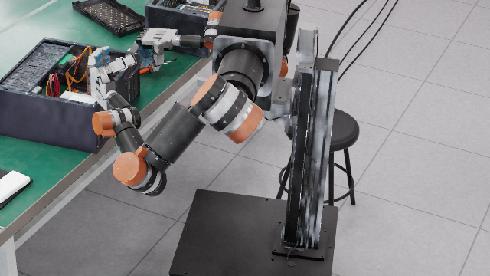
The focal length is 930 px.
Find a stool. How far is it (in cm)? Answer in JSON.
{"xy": [344, 139], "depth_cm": 381.4}
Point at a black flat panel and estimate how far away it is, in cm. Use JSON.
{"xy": [2, 204], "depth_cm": 283.8}
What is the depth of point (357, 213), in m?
4.166
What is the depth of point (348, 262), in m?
3.875
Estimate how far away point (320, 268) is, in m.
3.280
